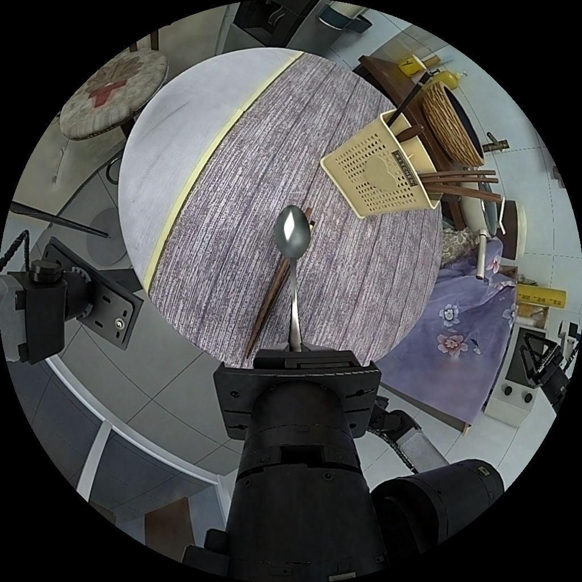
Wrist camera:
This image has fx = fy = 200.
the oval bowl metal spoon at 298,228/the cooking pan at 476,228 farther from lens ... The cooking pan
the cream plastic utensil holder at 385,165 camera distance ... 22cm
true distance the yellow cylinder at 518,296 to the seat at 126,134 ... 199cm
true distance pixel 163,314 to pixel 494,325 ... 126cm
the seat at 126,134 depth ... 39cm
